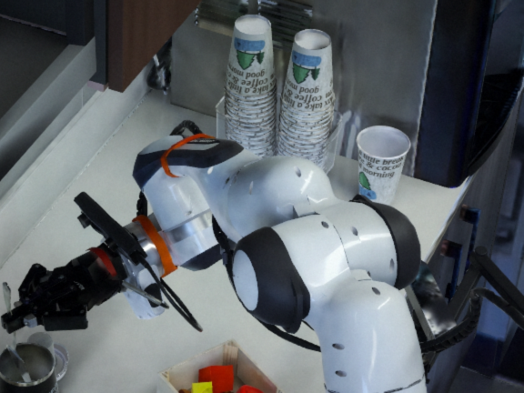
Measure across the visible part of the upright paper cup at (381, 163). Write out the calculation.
Real size ≈ 7.5 cm
Edge pixels: (358, 156), (401, 170)
Size in pixels = √((401 − 358)² + (170 − 156)²) = 45 px
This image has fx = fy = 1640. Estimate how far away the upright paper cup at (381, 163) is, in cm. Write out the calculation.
Depth = focal length × real size ÷ size in pixels = 1640 × 7.5 ÷ 45 = 273.3 cm
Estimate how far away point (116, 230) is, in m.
2.165
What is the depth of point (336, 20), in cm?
267.4
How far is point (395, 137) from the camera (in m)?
2.712
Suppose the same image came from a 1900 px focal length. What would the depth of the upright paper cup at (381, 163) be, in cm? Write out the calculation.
Depth = focal length × real size ÷ size in pixels = 1900 × 7.5 ÷ 45 = 316.7 cm
